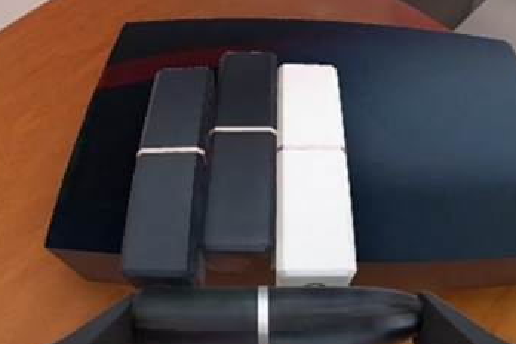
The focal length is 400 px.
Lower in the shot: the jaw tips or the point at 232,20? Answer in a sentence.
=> The jaw tips are lower in the shot.
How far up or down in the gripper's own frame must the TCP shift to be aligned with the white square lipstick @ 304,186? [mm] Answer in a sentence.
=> In gripper coordinates, the vertical correction needed to align with the white square lipstick @ 304,186 is 29 mm up.
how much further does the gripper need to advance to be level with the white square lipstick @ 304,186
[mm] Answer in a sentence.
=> For the fingertips to be even with the white square lipstick @ 304,186, the arm must advance 20 mm.
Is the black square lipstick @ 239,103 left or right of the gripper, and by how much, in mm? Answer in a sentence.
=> The left/right displacement of the black square lipstick @ 239,103 relative to the tool tip is 13 mm left.
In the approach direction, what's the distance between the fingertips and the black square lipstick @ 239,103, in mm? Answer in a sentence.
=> Along the tool axis, the black square lipstick @ 239,103 sits beyond the tool tip by 46 mm.
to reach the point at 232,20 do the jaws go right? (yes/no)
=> No.
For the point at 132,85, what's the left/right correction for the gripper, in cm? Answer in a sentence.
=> The off-center distance of the point at 132,85 from the gripper centerline is 6.2 cm left.
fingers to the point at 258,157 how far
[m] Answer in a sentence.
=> The straight-line distance between the gripper tips and the point at 258,157 is 0.044 m.
